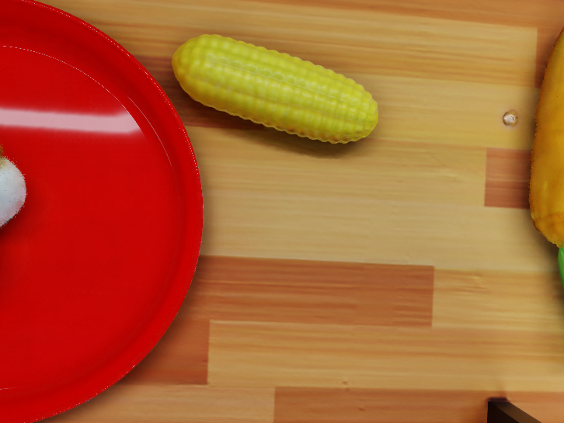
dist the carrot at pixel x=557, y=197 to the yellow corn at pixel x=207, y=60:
16.4 centimetres
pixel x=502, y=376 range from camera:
33.4 centimetres
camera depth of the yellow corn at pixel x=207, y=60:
30.5 centimetres
